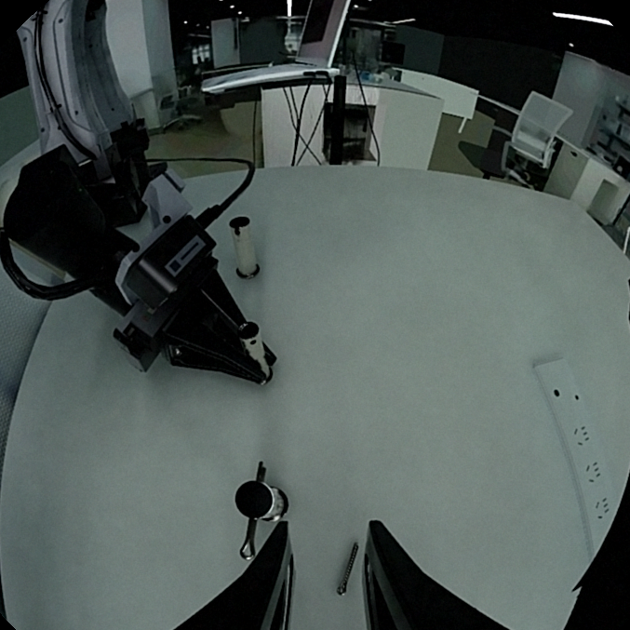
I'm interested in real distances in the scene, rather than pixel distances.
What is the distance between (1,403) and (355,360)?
0.44 m

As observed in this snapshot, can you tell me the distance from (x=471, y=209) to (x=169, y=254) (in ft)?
1.57

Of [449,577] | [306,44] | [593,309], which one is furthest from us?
[306,44]

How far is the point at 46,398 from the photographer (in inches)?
7.97

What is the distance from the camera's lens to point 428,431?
20.6cm

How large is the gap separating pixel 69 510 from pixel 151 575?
9.3 centimetres

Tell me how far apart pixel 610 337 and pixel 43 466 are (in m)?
0.70

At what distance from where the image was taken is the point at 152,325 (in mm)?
166

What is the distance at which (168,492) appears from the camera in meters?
0.17

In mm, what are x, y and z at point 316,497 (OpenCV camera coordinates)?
(1, 125, 175)

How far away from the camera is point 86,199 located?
0.14m

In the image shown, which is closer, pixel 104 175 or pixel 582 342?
pixel 104 175

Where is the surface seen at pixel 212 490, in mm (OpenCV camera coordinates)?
(-74, 124, 174)

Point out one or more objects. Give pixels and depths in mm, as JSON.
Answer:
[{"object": "laptop", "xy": [310, 50], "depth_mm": 515}, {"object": "long white strip", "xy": [570, 431], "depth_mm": 190}, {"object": "silver metal pin", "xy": [245, 271], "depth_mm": 298}]

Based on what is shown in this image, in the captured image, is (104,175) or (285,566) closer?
(285,566)

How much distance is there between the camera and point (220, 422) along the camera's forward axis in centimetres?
20.7

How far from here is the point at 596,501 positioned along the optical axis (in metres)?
0.14

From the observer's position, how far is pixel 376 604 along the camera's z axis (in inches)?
2.28
